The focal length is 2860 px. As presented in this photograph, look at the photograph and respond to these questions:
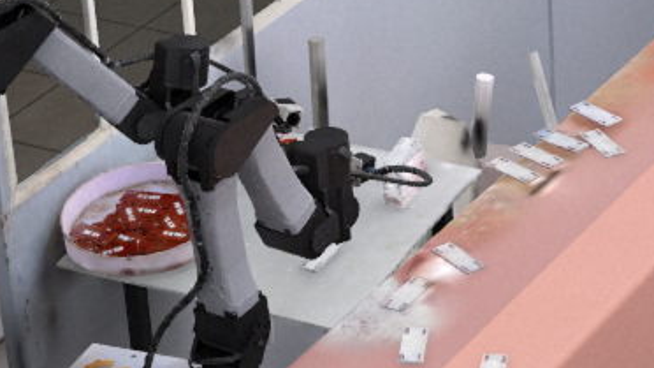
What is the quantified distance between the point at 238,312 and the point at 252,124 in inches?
9.59

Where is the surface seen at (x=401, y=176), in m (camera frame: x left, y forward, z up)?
(-0.103, 3.939, 0.010)

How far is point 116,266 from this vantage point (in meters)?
3.891

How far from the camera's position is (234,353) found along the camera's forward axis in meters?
3.472

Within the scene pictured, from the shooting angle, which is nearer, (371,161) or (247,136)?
(247,136)

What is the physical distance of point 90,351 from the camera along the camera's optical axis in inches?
148.43

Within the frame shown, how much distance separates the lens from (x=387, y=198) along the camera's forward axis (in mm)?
3957

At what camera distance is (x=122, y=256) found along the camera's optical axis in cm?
392.0

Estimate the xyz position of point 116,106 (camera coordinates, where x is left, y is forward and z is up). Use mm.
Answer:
(277, 3769, 102)

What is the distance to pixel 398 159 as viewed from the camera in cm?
394.6

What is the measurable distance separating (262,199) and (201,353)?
0.205m

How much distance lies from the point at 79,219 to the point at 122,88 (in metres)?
0.321

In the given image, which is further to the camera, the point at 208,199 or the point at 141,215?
the point at 141,215

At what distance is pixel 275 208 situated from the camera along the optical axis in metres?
3.465

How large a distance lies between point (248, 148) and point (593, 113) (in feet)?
1.926

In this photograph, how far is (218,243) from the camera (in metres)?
3.386
